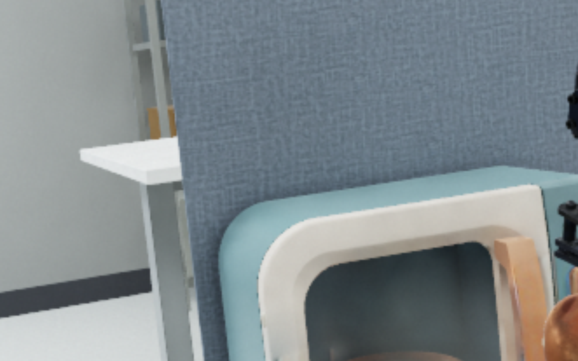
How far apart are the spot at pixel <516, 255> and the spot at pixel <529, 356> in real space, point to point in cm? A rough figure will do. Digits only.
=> 6
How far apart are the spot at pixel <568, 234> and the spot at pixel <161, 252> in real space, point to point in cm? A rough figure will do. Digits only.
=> 189
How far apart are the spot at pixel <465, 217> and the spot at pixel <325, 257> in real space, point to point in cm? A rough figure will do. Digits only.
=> 8
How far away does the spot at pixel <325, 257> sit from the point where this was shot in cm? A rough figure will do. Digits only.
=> 60
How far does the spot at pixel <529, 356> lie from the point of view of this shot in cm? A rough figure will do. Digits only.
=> 62
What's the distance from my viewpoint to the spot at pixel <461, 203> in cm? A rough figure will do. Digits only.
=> 62
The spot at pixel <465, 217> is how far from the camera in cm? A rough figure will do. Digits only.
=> 62
